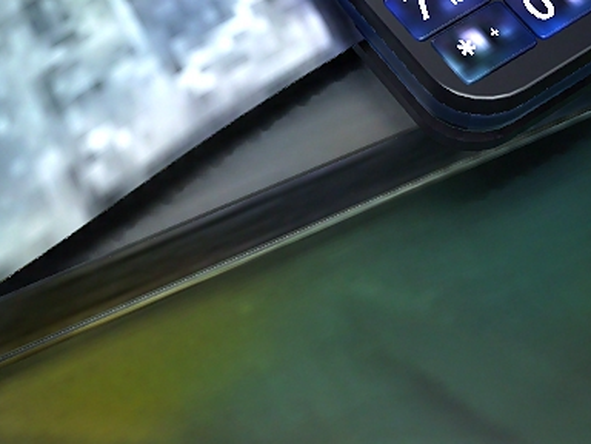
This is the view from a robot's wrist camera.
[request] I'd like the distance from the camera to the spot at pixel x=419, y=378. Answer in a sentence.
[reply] It's 182 mm away.
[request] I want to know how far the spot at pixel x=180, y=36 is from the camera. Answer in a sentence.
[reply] It's roughly 161 mm from the lens.
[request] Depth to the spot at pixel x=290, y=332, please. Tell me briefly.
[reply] Close to 186 mm.
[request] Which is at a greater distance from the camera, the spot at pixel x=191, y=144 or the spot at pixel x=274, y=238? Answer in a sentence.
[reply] The spot at pixel x=274, y=238 sits farther back.
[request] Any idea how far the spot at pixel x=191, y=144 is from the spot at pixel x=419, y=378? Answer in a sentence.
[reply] It comes to 63 mm.
